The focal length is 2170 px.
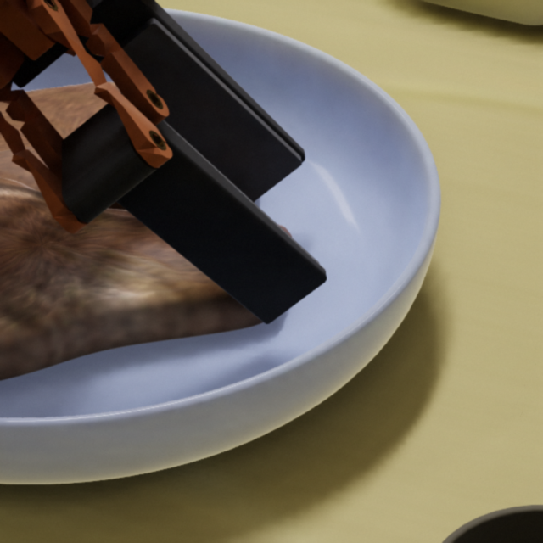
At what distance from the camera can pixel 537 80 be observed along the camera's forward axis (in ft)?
2.326

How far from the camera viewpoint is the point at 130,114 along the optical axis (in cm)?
51.1

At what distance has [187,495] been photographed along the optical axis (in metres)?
0.540

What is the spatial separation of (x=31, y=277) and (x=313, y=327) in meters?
0.078

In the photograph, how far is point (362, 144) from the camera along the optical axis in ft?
2.105

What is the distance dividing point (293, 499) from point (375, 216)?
11.6 centimetres

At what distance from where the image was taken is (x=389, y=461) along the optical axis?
55.0 centimetres

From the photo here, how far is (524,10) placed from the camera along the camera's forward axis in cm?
73.1

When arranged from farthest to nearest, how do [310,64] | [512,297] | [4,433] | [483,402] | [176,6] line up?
1. [176,6]
2. [310,64]
3. [512,297]
4. [483,402]
5. [4,433]

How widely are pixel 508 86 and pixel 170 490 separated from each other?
0.739ft

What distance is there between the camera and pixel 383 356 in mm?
586

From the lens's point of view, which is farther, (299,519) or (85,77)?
(85,77)

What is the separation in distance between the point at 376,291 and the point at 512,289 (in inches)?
1.61

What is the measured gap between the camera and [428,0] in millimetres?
749

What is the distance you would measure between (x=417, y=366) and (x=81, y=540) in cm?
11.0

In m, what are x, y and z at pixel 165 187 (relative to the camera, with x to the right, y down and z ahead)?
(-0.027, -0.021, 0.543)

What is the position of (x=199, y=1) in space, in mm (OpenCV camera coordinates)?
(-25, -94, 755)

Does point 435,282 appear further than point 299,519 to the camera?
Yes

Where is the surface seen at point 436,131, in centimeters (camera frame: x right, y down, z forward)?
(5.2, -4.4, 68.2)

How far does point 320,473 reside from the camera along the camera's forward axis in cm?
54.7

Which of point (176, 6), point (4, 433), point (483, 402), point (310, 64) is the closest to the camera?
point (4, 433)

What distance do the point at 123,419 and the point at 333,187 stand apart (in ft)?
0.512
